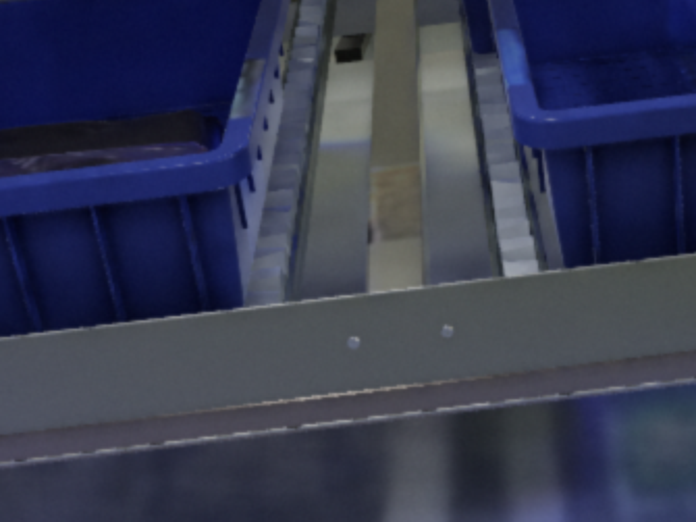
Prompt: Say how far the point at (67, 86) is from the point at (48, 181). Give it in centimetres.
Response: 46.9

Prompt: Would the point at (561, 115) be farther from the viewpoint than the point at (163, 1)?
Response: nope

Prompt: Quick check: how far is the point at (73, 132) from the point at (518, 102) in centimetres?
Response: 41.5

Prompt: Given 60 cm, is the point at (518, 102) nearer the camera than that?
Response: nope

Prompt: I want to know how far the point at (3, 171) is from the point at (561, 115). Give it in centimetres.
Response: 45.1

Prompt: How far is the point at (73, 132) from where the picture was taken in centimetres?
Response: 125.9

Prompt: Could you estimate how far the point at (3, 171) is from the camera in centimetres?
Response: 119.4

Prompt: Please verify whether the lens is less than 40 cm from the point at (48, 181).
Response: nope

